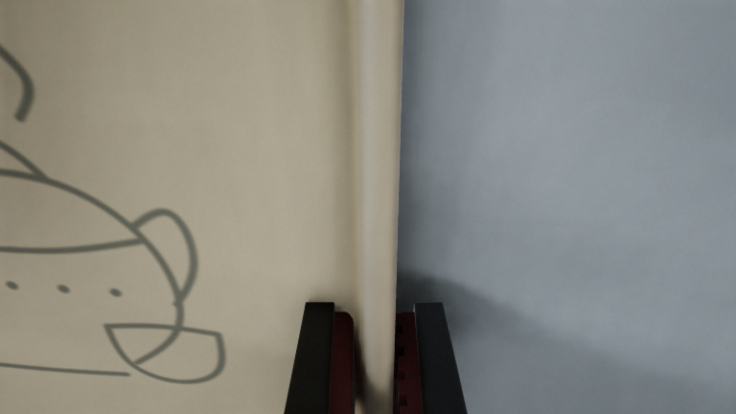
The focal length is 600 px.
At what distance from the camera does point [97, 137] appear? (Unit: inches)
3.1 in.
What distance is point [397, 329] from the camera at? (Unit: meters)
0.093 m.
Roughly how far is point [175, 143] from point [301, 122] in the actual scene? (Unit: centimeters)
1.8 cm.
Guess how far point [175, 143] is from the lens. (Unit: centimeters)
7.9 cm.
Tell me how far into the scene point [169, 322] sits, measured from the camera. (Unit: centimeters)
10.3 cm.
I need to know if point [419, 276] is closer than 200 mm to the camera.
Yes.
